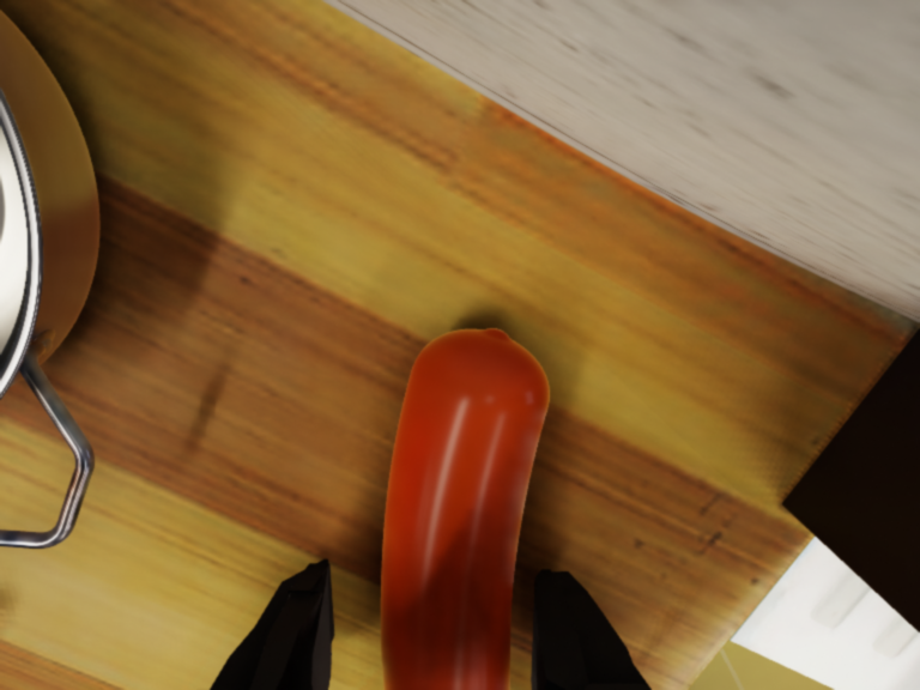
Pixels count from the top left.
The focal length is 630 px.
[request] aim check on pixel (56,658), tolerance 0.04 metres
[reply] no
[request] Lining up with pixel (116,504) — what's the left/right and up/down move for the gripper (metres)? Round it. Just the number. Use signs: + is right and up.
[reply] -0.07, 0.02
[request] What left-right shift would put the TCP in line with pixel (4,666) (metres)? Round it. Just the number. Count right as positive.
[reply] -0.11
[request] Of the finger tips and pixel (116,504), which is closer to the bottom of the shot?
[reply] the finger tips
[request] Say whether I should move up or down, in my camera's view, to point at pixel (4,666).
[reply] down
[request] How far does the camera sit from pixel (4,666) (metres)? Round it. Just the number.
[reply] 0.16
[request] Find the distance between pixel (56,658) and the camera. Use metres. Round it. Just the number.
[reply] 0.16
